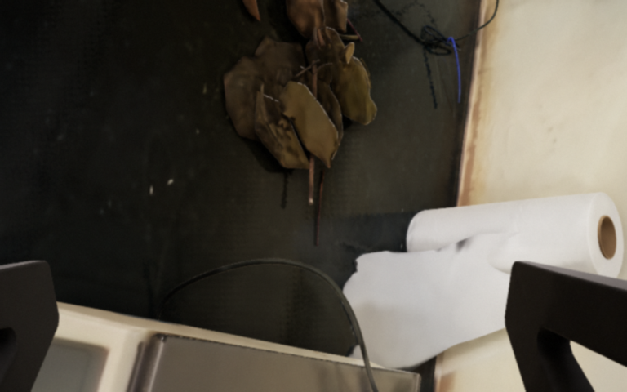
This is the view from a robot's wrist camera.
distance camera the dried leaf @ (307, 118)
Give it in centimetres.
46.6 centimetres

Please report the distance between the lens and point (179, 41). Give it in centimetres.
41.9 centimetres

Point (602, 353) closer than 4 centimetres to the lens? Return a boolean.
false

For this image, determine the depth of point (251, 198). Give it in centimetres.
45.1 centimetres

